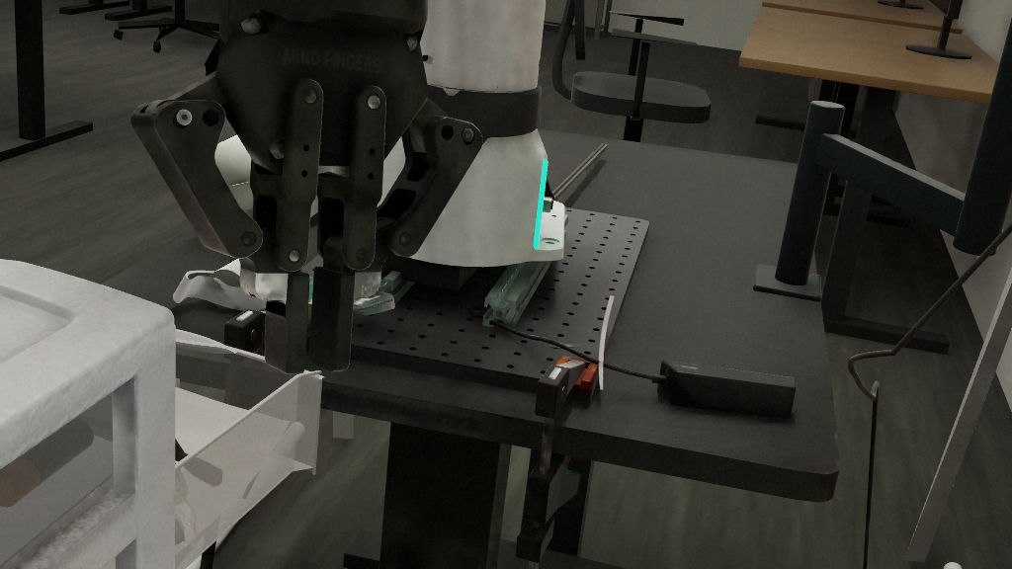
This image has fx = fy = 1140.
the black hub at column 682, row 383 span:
9.3 cm.
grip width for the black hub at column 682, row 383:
3.2 cm.
